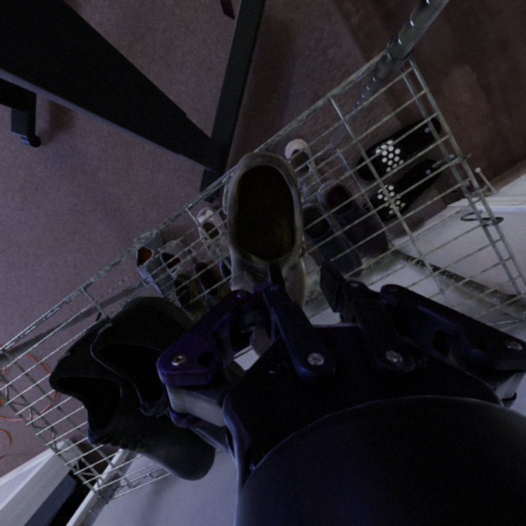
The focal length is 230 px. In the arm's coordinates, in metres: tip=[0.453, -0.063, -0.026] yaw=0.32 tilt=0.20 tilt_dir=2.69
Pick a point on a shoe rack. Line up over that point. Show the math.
Shoe rack: pixel (403, 48)
Spot straight below the gripper: (296, 256)
Gap right in the image ~ 0.113 m
Gap up in the image ~ 0.211 m
Image right, in the arm's axes = (cos(yaw), sin(yaw)) = (cos(0.32), sin(0.32)) = (0.949, 0.315)
Image up, in the arm's axes = (-sin(yaw), cos(yaw)) = (-0.315, 0.949)
Move = gap right * image right + gap up * image up = 0.113 * (0.949, 0.315) + 0.211 * (-0.315, 0.949) = (0.041, 0.236) m
Target = tip + move = (0.453, -0.063) + (0.041, 0.236) = (0.494, 0.173) m
Distance to move = sqrt(0.041**2 + 0.236**2) = 0.240 m
Lined up already (within 0.02 m)? 0.240 >= 0.02, so no
